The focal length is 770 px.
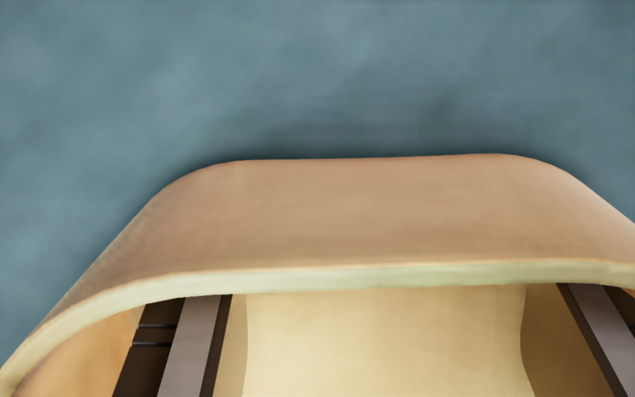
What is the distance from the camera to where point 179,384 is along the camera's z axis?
0.304ft

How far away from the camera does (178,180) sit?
0.460 ft

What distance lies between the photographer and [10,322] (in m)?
0.159

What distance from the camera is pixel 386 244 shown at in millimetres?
96

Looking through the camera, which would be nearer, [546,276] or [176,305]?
[546,276]

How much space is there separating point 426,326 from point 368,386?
1.9 cm

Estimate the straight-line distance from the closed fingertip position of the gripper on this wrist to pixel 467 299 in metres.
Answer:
0.030

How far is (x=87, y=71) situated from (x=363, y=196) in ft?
0.180

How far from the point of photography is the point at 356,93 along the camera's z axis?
0.446 feet

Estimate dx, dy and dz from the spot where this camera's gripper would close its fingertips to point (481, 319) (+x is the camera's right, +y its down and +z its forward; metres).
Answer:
(0.021, 0.005, 0.026)

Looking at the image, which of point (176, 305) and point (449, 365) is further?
point (449, 365)

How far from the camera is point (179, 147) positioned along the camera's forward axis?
0.462 ft

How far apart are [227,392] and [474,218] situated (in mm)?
41

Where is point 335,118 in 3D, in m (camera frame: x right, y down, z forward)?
(0.003, -0.014, 0.138)

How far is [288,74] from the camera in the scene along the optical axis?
134 millimetres

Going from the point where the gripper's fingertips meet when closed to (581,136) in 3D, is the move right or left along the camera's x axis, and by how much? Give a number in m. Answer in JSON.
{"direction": "right", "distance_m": 0.037}

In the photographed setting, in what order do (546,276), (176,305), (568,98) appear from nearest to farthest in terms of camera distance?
1. (546,276)
2. (176,305)
3. (568,98)

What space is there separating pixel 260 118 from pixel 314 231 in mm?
42

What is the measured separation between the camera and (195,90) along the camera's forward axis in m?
0.136

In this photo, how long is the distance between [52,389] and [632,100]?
110 millimetres

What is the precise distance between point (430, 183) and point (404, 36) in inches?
1.06

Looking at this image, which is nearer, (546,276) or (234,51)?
(546,276)

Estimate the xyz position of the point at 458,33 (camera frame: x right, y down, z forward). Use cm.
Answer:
(2.4, -2.8, 13.1)

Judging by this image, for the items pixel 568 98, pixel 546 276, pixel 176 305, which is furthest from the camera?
pixel 568 98

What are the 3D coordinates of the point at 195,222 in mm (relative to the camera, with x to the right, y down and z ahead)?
(-17, 3, 107)

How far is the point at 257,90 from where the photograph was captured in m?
0.136

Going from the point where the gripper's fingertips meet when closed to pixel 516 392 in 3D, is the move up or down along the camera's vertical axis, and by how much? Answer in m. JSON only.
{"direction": "down", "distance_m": 0.021}
